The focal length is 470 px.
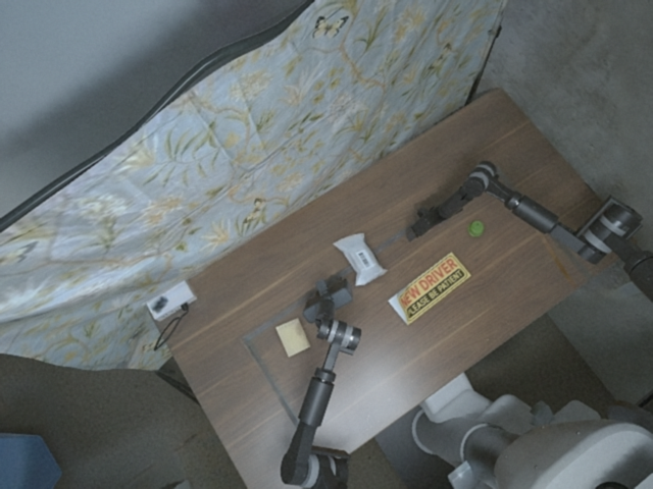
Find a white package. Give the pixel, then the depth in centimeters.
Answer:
(358, 262), 154.1 centimeters

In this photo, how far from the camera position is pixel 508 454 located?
104.2 cm

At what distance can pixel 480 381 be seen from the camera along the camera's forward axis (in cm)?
230.6

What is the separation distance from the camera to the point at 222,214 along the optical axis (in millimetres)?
1183

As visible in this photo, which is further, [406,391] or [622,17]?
[406,391]

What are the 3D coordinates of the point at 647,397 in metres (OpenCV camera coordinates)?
(0.684, 0.327, 1.012)

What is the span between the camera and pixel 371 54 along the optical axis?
1.08 metres

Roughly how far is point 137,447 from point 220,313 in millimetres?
1153

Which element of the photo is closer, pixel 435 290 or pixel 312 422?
pixel 312 422

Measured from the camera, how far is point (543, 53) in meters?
1.49

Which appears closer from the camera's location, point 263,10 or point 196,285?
point 196,285

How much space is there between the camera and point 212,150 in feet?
3.08

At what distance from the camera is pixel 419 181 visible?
5.423ft

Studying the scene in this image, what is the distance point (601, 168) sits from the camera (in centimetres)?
154.8

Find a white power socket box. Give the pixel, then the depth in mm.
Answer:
(170, 300), 1494 mm

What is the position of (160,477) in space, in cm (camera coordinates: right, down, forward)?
(-76.6, 107.7, 219.3)

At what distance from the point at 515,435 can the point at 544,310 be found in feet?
1.50

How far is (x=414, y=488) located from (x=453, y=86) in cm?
172.7

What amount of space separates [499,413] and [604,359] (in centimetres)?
87.7
